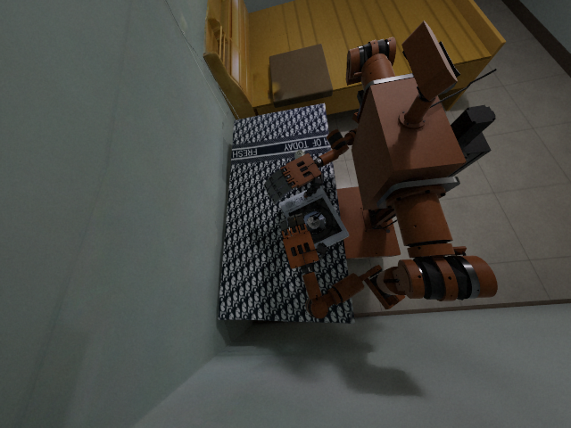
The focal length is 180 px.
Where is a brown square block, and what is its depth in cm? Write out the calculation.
Position in the image: (290, 87)
Edges: (271, 83), (328, 69)
Apparent size = sqrt((328 - 271)**2 + (83 - 69)**2) = 59 px
True size ~ 52.2 cm
Distance = focal length * true size / apparent size = 180 * 52.2 / 59 = 159.3 cm
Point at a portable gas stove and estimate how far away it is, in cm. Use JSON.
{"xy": [286, 205], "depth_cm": 99.7}
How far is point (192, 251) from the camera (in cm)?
86.7
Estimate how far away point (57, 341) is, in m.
0.388
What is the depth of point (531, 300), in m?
1.338
